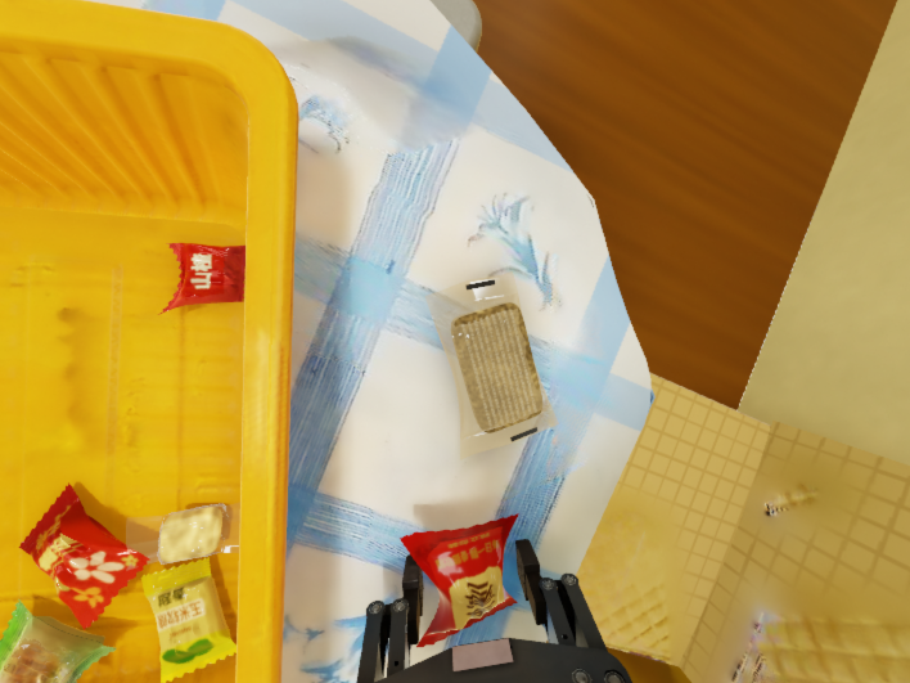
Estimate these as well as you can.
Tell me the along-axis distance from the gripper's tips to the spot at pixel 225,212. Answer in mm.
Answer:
5 millimeters
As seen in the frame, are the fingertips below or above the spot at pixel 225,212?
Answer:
below
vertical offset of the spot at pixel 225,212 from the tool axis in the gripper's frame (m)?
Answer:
0.174 meters up
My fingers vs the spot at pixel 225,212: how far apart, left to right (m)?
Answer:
0.111 meters left
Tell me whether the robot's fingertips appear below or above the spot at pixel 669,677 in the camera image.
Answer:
above
